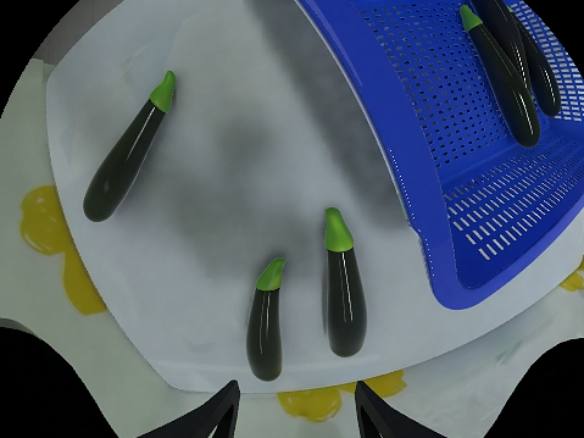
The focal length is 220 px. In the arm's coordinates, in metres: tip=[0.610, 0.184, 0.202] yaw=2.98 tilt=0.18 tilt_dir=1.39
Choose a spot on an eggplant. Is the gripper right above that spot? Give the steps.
Eggplant: pixel (263, 360)
Where the gripper would land: (299, 279)
Gap right in the picture ≈ -0.038 m
Gap up in the picture ≈ -0.083 m
Picture right, in the arm's axes = (cos(yaw), sin(yaw)) = (cos(2.98), sin(2.98)) = (-0.987, 0.161)
Picture up, in the arm's axes = (-sin(yaw), cos(yaw)) = (-0.161, -0.987)
Move = gap right · picture right + gap up · picture up = -0.038 · (-0.987, 0.161) + (-0.083) · (-0.161, -0.987) = (0.051, 0.076) m
Goal = tip + move = (0.610, 0.184) + (0.051, 0.076) = (0.661, 0.260) m
Distance to move = √(0.051² + 0.076²) = 0.092 m
Lined up (within 0.02 m)? 0.092 ≥ 0.02, so no
